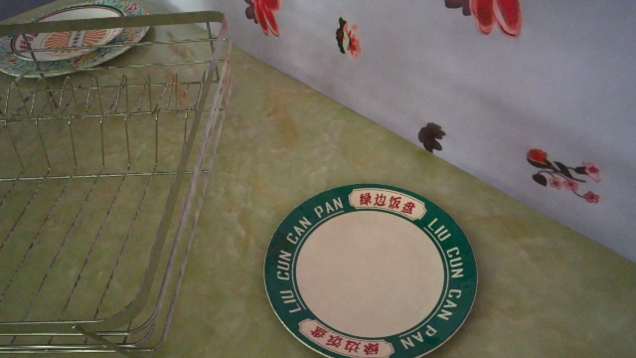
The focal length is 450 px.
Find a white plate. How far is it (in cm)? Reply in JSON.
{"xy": [316, 276], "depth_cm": 39.8}
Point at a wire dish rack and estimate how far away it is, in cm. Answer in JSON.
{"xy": [141, 299], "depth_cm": 27.6}
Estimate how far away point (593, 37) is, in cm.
31.9
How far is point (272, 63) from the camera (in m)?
0.65
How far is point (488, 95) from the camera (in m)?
0.41
